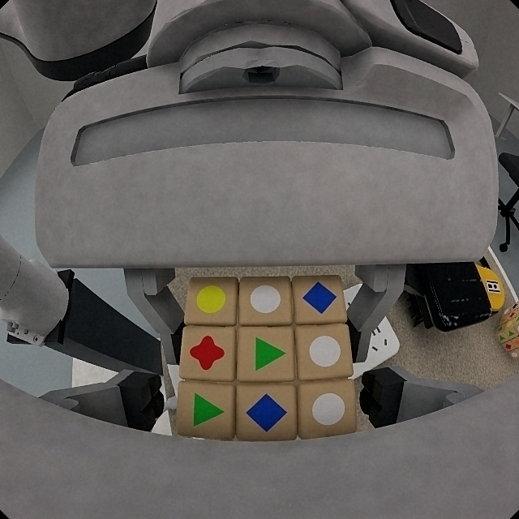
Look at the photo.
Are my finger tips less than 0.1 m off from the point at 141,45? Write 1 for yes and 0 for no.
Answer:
0
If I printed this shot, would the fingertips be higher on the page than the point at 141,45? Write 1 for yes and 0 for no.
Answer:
0
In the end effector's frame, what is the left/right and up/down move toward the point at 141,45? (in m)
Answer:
Left: 0.087 m and up: 0.208 m
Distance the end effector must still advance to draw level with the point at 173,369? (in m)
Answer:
0.121 m
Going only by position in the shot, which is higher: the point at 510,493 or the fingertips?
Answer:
The fingertips
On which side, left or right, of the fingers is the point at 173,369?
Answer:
Left
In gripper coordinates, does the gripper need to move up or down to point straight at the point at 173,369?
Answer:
Down
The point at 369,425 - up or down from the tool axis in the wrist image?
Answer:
Down
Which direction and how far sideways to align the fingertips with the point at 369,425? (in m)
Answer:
Right: 0.108 m
